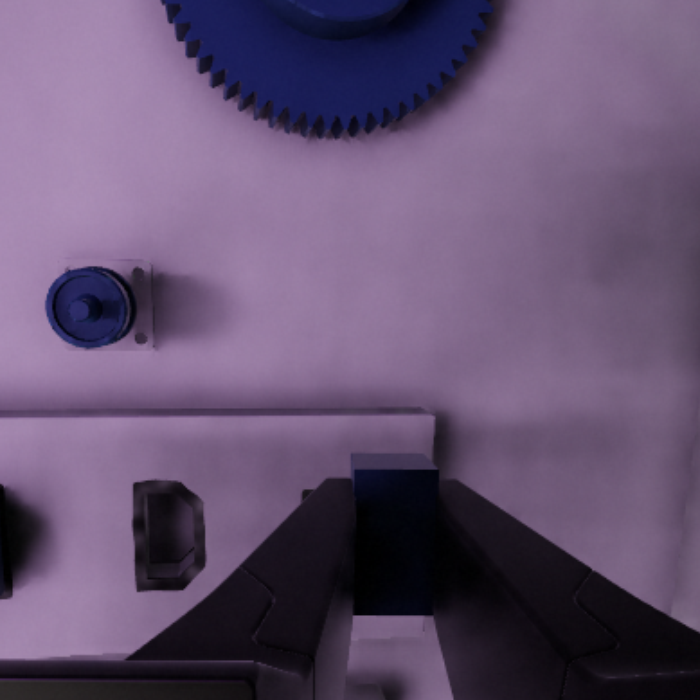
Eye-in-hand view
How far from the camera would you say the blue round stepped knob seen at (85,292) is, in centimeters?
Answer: approx. 11.8 cm
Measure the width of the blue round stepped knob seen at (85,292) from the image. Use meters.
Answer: approx. 0.012 m
